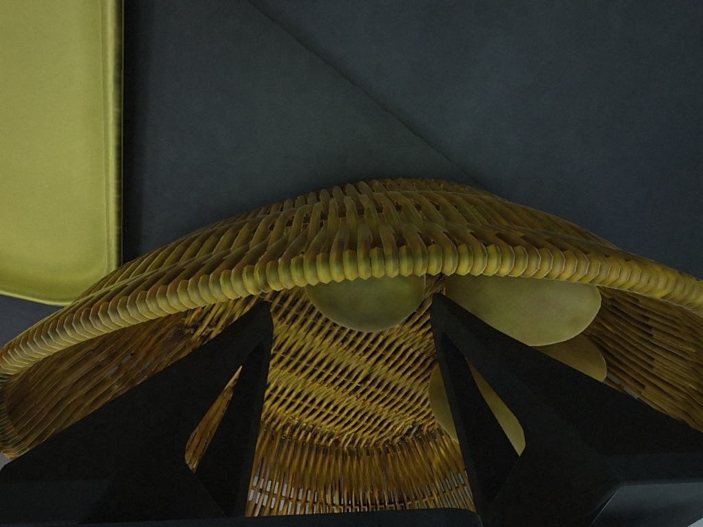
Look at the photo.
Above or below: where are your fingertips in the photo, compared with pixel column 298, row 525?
above
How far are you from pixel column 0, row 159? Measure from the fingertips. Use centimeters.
15.6 centimetres
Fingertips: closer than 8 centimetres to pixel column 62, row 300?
no
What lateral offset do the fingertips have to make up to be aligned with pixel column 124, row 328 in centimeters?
left 9.8 centimetres
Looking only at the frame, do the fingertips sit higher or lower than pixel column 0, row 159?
lower
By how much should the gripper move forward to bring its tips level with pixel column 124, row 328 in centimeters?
0.7 centimetres
